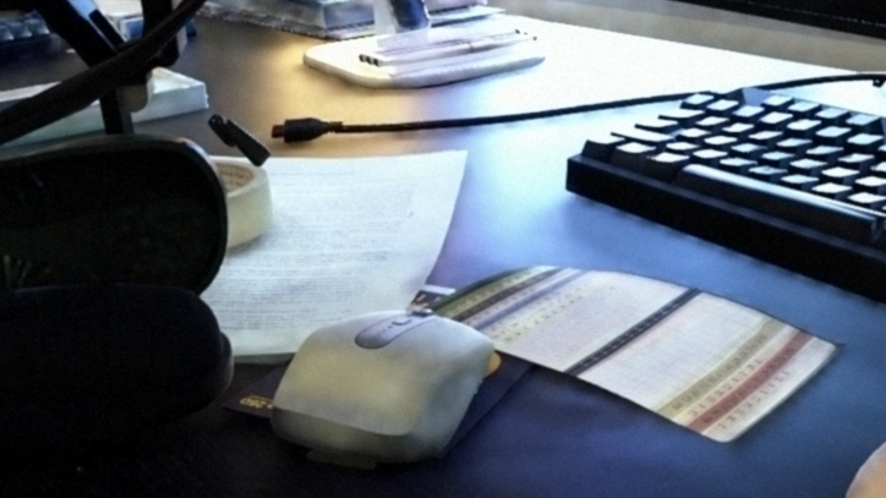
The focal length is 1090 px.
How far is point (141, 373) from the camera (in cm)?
36.2
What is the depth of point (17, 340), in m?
0.37
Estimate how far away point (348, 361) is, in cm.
36.9
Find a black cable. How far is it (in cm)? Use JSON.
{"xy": [310, 129], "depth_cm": 73.5}
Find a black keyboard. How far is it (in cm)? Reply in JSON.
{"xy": [815, 208], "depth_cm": 49.6}
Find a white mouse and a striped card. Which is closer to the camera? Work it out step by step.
White mouse: pixel (356, 382), depth ≈ 36.3 cm
Striped card: pixel (640, 333), depth ≈ 44.1 cm
Comparison: 36.3 < 44.1
Closer: white mouse
